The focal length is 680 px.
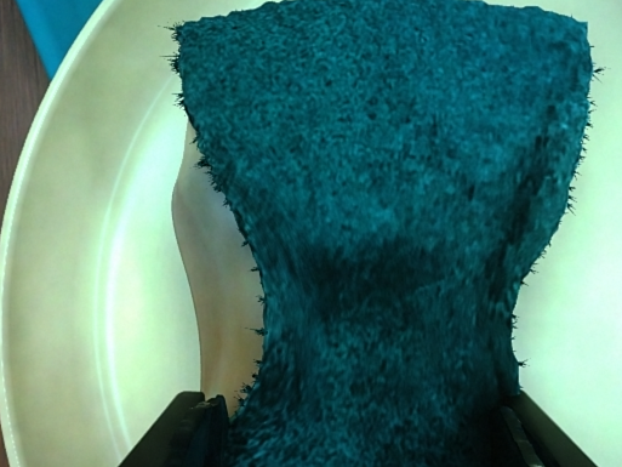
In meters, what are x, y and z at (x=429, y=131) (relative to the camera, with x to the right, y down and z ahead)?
(0.015, -0.013, 0.087)

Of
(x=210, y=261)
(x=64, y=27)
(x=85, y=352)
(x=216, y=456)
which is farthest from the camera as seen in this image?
(x=64, y=27)

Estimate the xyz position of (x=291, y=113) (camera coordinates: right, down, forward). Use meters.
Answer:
(-0.003, -0.016, 0.089)

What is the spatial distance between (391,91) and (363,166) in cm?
1.0

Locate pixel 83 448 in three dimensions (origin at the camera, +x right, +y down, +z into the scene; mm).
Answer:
(-43, 41, 129)

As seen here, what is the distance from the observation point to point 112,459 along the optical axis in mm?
133

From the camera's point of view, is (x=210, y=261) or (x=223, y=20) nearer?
(x=223, y=20)

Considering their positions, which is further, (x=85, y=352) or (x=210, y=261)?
(x=85, y=352)

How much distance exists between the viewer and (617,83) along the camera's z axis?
13.6cm

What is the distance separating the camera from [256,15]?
0.09m

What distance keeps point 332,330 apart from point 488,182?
0.092ft

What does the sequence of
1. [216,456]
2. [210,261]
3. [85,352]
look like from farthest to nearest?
[85,352], [210,261], [216,456]

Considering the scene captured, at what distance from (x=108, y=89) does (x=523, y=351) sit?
95mm

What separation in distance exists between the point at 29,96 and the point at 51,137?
0.14 meters

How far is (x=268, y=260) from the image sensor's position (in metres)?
0.10

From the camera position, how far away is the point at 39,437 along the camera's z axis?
0.400 feet

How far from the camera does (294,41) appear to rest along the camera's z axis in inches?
3.49

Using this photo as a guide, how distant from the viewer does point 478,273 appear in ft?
0.29

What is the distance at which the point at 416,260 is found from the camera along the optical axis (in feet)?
0.29

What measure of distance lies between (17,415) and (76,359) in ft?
0.06

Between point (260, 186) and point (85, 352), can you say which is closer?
point (260, 186)

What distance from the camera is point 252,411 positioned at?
0.304 feet

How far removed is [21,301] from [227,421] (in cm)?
5.4
